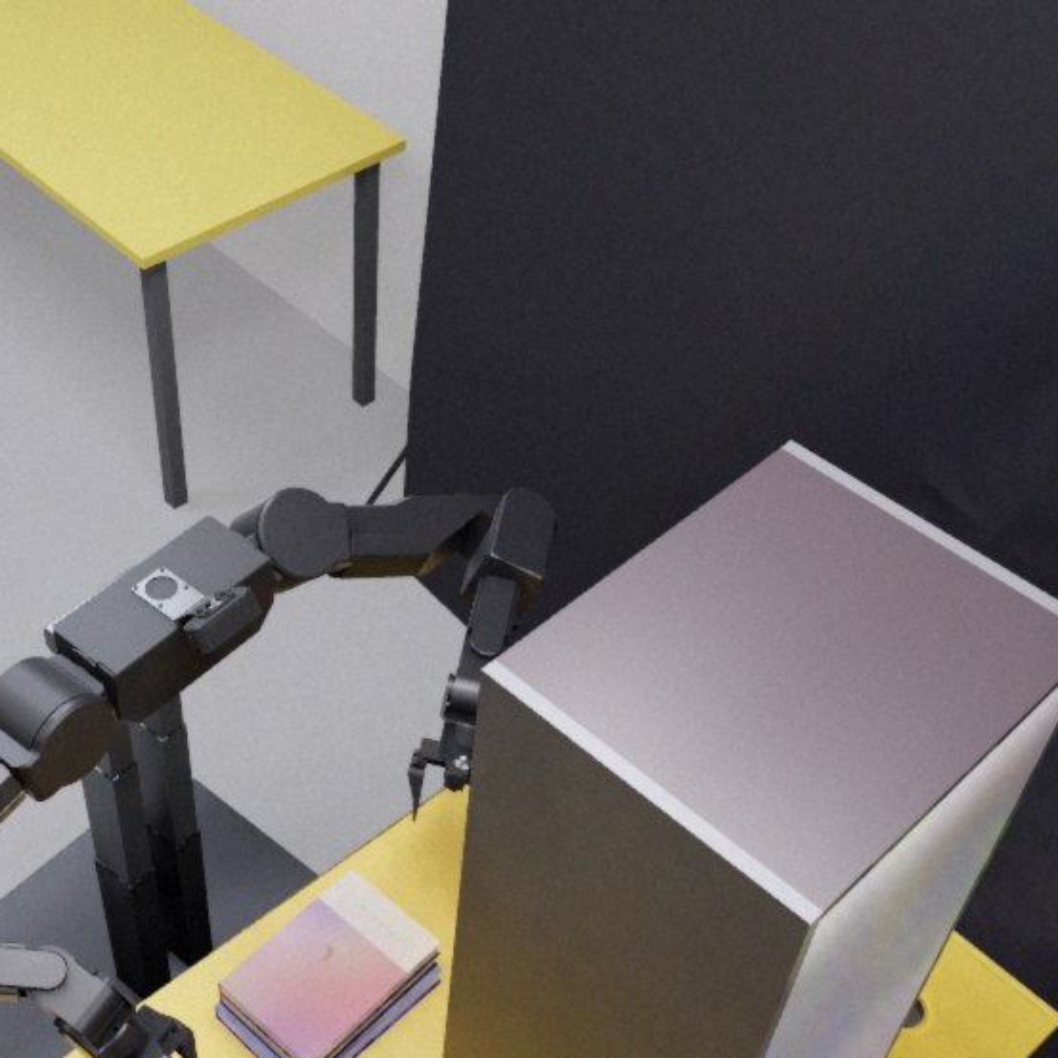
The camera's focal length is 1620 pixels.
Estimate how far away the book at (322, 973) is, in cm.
209.6
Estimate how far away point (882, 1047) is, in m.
1.750
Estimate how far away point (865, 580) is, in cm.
133.7
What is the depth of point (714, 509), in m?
1.392
